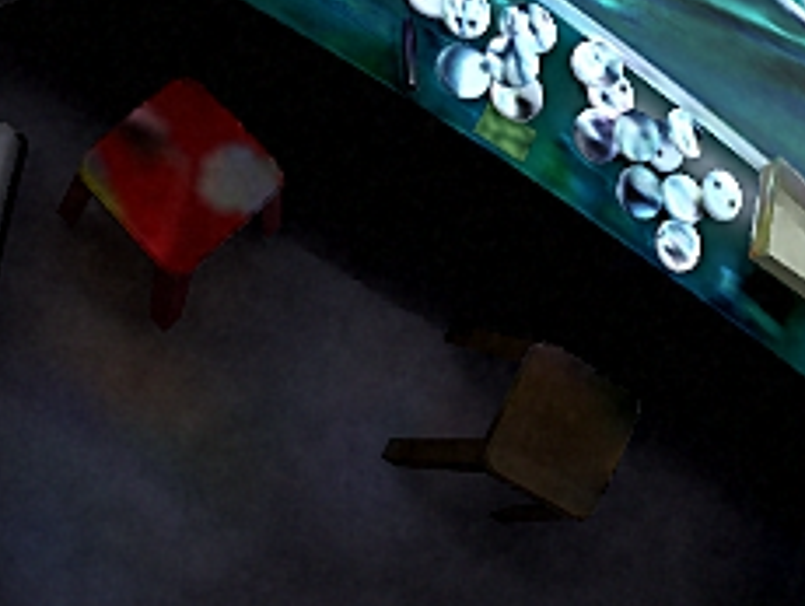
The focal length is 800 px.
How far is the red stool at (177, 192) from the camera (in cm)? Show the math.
Real size ≈ 28.0 cm
Edge pixels: (130, 237), (246, 129)
Apparent size = √((246 − 130)² + (237 − 129)²) = 158 px
Depth = focal length × real size ÷ apparent size = 800 × 28.0 ÷ 158 = 141.8 cm
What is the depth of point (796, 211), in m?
1.255
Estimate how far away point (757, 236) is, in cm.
120.4
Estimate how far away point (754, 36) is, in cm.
133.1
